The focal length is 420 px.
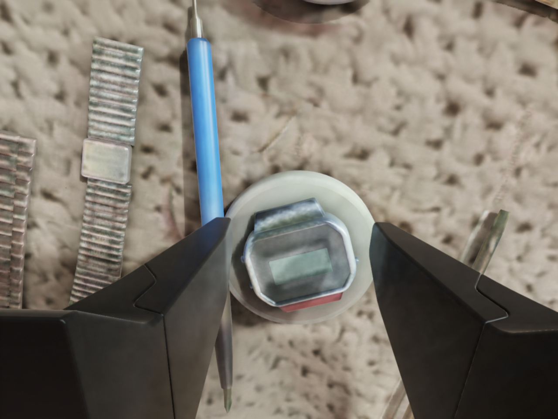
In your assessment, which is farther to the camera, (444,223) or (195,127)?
(444,223)

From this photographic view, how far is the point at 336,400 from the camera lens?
176 millimetres

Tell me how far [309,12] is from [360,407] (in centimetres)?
15.4

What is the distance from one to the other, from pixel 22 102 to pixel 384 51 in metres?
0.12

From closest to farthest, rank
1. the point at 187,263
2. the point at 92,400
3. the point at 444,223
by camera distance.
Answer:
1. the point at 92,400
2. the point at 187,263
3. the point at 444,223

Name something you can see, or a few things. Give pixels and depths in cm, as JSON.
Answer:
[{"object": "silver watch band", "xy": [109, 144], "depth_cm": 13.6}]

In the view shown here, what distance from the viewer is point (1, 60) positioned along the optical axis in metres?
0.13

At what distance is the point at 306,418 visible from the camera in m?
0.18

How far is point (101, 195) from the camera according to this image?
0.476 ft

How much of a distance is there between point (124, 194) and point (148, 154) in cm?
1.6

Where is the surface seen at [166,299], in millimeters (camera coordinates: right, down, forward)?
(-17, 14, 65)

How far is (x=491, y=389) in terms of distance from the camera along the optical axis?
6.0 centimetres

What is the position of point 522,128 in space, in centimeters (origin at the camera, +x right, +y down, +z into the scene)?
(8.0, -2.7, 13.8)

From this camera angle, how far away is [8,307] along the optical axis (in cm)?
16.0

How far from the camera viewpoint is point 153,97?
0.14m

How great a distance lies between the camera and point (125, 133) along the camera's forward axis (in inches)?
5.40

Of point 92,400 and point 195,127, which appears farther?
point 195,127

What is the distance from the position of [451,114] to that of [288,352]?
108mm
